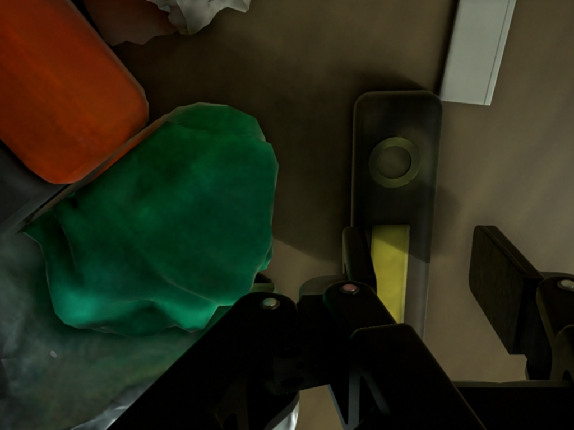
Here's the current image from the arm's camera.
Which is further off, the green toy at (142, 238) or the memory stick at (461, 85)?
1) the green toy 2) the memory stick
2)
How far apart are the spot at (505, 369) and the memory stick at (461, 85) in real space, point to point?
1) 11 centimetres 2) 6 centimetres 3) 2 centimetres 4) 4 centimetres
1)
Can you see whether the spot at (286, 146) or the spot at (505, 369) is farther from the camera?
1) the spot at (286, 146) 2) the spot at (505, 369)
2)
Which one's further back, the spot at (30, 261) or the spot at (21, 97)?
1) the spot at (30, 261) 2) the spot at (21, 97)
1)
